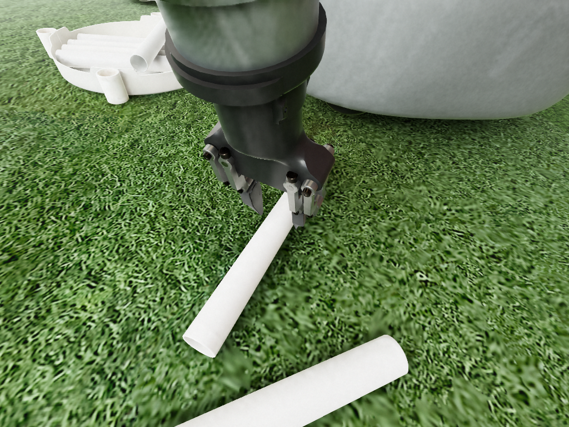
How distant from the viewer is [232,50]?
0.094 m

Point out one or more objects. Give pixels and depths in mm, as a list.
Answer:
- white tube (209,336): 199 mm

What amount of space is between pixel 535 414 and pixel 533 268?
157 mm

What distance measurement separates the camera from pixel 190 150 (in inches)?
15.85

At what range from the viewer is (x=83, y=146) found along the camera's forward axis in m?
0.390

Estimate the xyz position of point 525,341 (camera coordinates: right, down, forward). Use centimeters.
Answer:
(21.6, 11.4, 24.2)

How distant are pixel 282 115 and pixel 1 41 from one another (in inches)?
33.99

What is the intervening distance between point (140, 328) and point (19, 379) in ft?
0.269

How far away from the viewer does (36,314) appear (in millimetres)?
228

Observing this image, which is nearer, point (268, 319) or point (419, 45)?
point (268, 319)

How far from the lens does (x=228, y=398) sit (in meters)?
0.197

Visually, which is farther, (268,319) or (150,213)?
(150,213)

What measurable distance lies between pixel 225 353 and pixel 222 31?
218 millimetres

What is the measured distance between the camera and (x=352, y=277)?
0.903ft

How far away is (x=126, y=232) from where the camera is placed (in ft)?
0.964

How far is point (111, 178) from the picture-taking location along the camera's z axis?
13.79 inches

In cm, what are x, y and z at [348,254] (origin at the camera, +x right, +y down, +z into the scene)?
(7.0, 4.5, 29.4)
